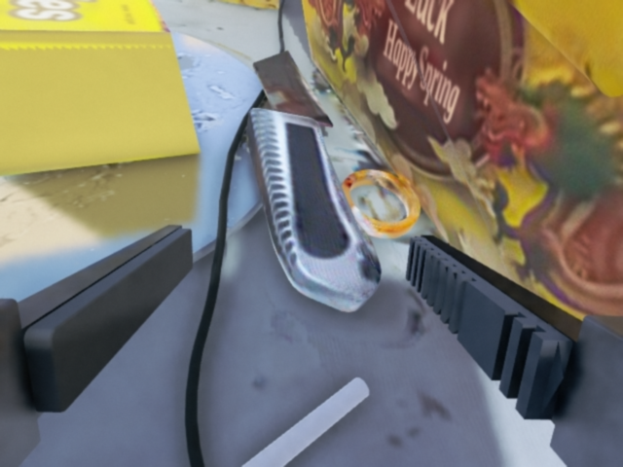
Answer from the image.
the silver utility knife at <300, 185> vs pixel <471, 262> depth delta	9 cm
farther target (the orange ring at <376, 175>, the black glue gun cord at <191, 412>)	the orange ring
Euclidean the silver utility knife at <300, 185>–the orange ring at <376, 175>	6 cm
